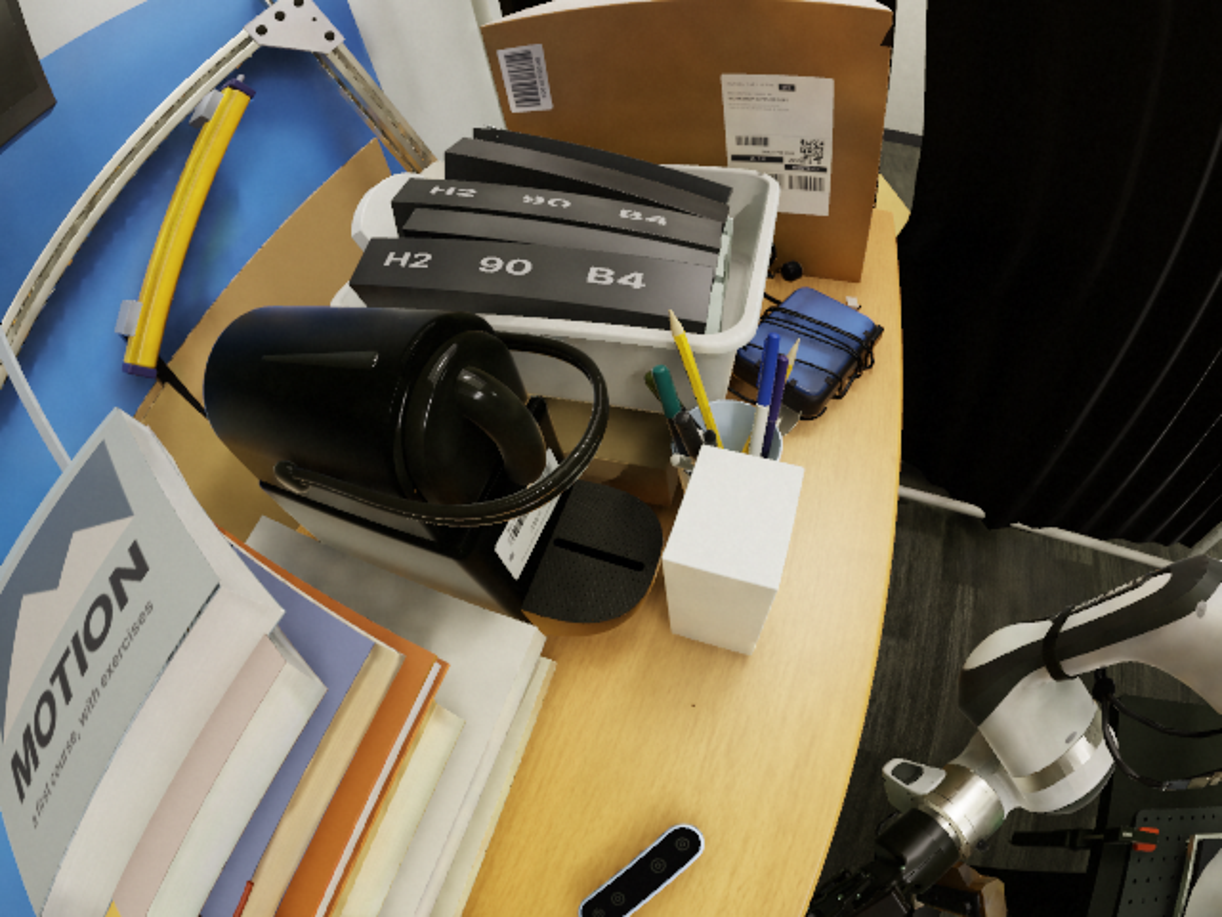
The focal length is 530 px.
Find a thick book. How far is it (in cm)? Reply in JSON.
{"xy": [203, 797], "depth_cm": 12.0}
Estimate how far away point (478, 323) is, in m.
0.249
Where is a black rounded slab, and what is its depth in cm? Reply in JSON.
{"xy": [587, 591], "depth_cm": 32.3}
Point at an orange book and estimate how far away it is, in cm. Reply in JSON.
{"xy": [375, 782], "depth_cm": 18.2}
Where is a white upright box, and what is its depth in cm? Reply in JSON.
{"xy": [732, 564], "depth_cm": 24.2}
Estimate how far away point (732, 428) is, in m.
0.377
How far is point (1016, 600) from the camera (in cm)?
115.1
